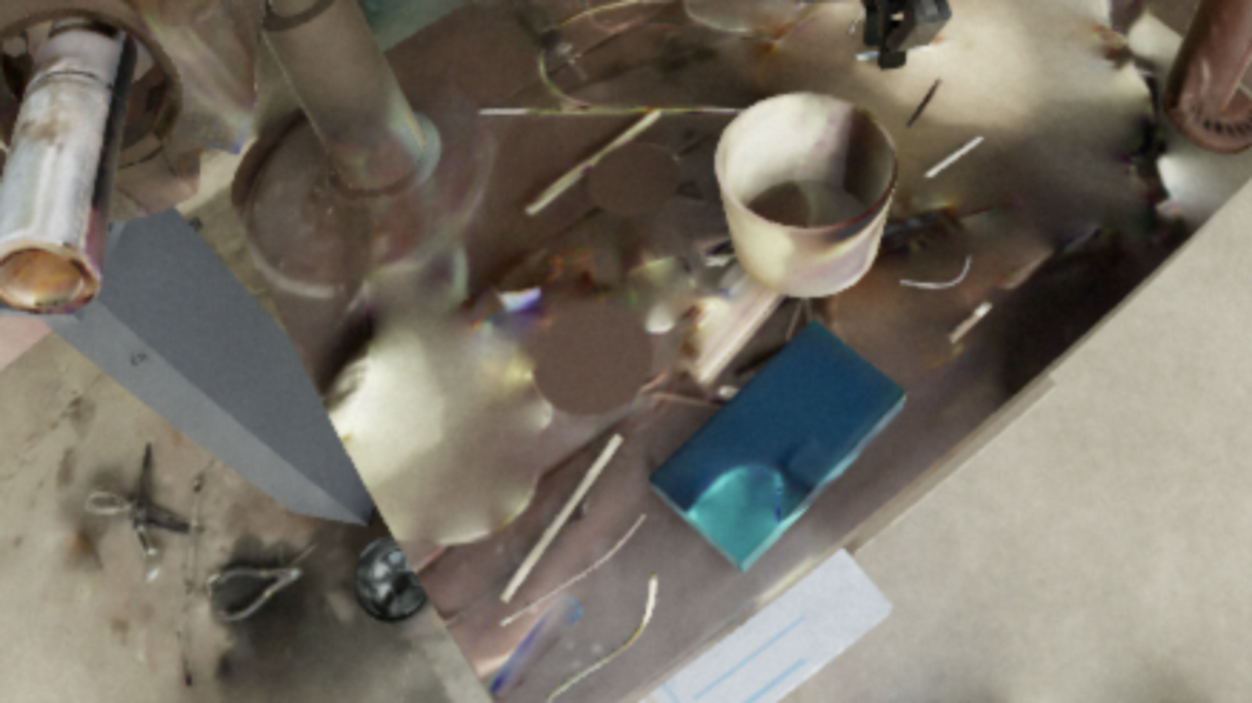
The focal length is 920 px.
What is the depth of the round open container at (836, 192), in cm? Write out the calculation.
Physical span ≈ 12.9 cm
Edge pixels: (806, 91), (806, 296)
Span in the image = 296 - 91 = 205 px
Distance from the camera = focal length · physical span / span in the image = 920 · 12.9 / 205 = 57.9 cm
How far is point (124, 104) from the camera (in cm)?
25.5
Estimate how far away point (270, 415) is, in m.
1.002
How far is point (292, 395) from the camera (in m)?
1.050
